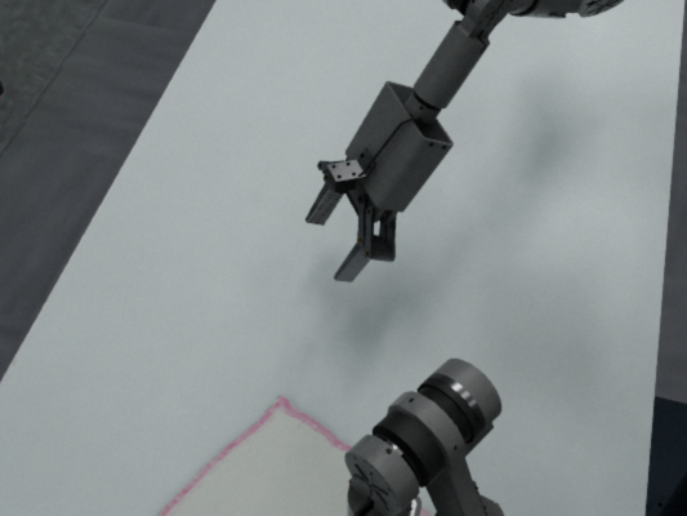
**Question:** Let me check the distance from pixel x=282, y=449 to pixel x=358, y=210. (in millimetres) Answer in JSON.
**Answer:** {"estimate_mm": 271}

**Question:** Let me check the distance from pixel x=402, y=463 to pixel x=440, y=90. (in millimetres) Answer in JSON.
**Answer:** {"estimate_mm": 478}

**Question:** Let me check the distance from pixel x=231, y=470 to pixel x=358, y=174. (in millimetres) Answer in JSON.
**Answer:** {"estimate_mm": 342}

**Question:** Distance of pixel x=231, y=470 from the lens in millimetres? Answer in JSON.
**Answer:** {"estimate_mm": 1003}

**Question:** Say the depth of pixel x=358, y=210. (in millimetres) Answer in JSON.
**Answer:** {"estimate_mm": 990}

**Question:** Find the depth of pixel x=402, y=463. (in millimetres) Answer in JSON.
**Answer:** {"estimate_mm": 532}

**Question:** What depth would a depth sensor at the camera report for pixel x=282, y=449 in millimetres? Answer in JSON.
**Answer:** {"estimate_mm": 1017}

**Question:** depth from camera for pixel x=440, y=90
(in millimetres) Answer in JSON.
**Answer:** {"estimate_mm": 917}

